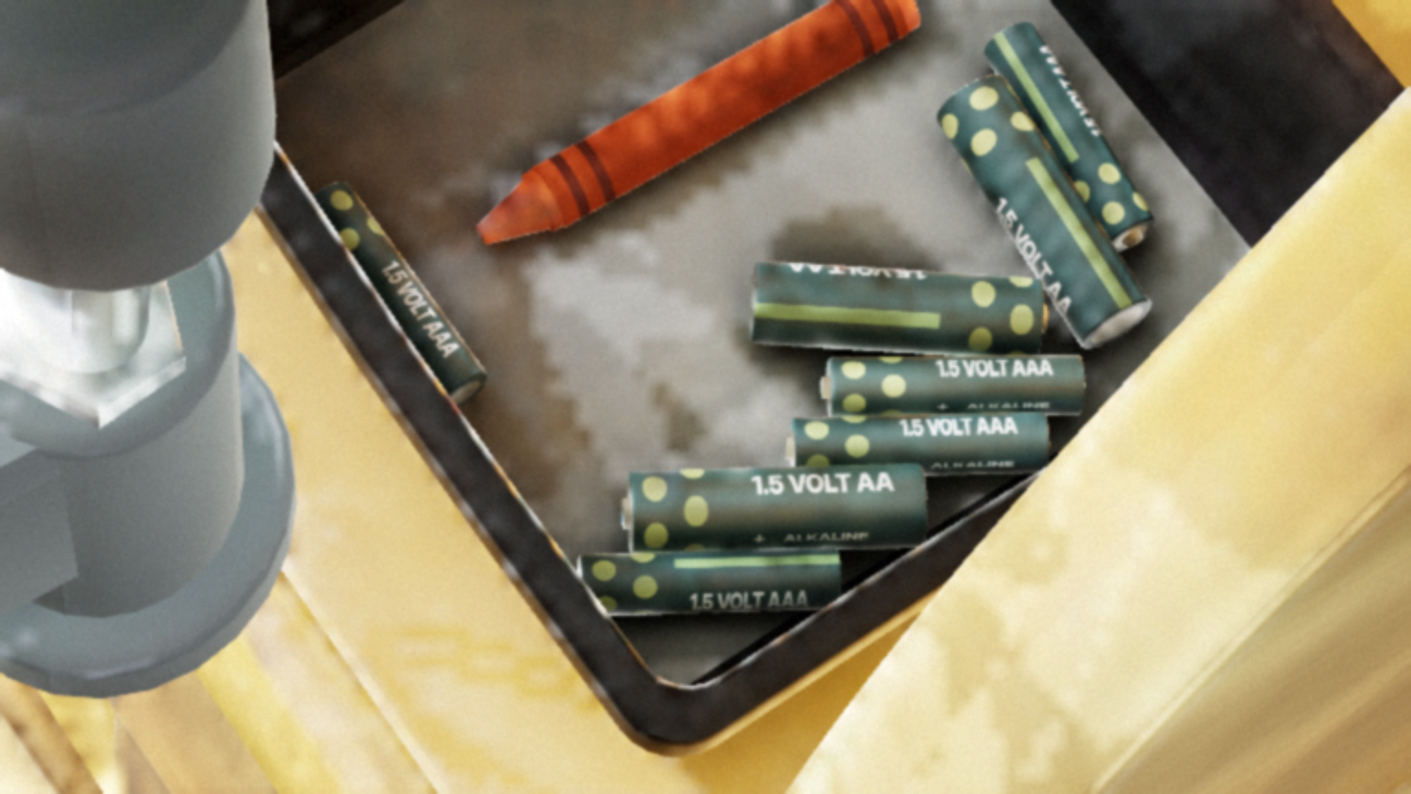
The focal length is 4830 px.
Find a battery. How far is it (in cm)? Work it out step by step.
Pixel: (809, 506)
Edges: (621, 513), (927, 505)
Apparent size = sqrt((927 - 621)^2 + (513 - 505)^2) = 306 px
True size: about 5.1 cm
Depth = focal length * true size / apparent size = 4830 * 5.1 / 306 = 80.5 cm
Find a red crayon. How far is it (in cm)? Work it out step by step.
Pixel: (774, 57)
Edges: (679, 86), (711, 144)
Apparent size = sqrt((711 - 679)^2 + (144 - 86)^2) = 66 px
True size: about 1.2 cm
Depth = focal length * true size / apparent size = 4830 * 1.2 / 66 = 87.8 cm
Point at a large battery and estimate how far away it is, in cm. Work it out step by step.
Pixel: (1038, 225)
Edges: (963, 86), (1122, 334)
Apparent size = sqrt((1122 - 963)^2 + (334 - 86)^2) = 295 px
True size: about 5.1 cm
Depth = focal length * true size / apparent size = 4830 * 5.1 / 295 = 83.5 cm
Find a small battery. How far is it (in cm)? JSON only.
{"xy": [772, 585], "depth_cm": 80.0}
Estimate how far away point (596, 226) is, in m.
0.834
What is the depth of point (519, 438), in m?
0.817
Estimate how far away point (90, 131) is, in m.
0.310
